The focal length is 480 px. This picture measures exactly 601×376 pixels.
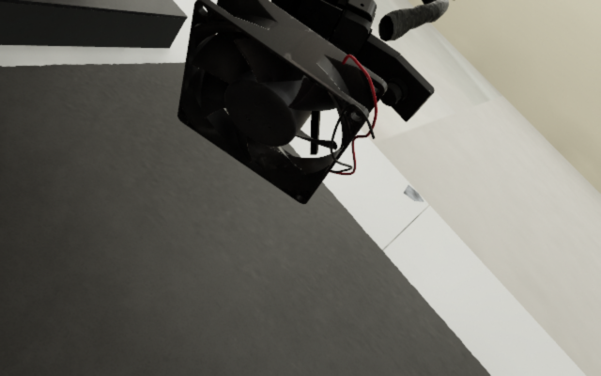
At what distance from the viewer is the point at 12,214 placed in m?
0.356

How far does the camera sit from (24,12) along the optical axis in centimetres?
46.7

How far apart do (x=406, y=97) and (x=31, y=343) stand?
0.299 meters

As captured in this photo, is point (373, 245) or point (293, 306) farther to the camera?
point (373, 245)

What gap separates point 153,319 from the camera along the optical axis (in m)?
0.370

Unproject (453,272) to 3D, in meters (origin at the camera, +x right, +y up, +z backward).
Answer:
(0.236, -0.130, -0.747)

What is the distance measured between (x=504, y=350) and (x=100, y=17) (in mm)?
681

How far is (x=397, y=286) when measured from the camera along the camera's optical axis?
604mm

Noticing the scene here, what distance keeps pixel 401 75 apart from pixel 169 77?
13.94 inches

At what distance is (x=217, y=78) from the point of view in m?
0.260

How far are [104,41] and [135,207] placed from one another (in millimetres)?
252

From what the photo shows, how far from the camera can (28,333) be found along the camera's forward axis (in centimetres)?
31.0

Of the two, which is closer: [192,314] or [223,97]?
[223,97]

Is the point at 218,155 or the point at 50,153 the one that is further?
the point at 218,155

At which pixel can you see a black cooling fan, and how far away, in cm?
[244, 48], 22.1 cm

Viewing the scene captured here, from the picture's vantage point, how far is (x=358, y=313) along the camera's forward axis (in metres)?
0.523

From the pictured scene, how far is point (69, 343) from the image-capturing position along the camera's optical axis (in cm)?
32.1

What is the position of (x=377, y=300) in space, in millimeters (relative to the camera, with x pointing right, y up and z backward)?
(89, -130, -559)
